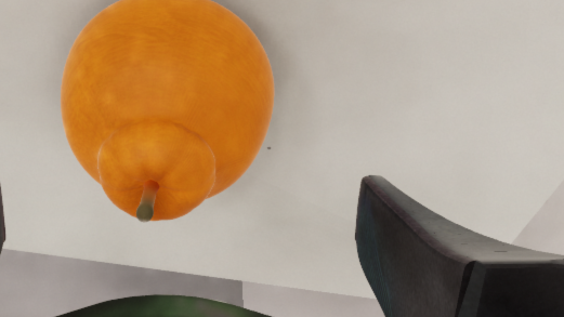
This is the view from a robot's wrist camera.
I'm curious how wide the orange produce @ x=160, y=111 is.
1. 8 centimetres 2. 13 centimetres
=> 1
How far away does the orange produce @ x=160, y=111 sit from the point where this was shot?
1. 7 centimetres 2. 23 centimetres 3. 4 centimetres 4. 13 centimetres
=> 2
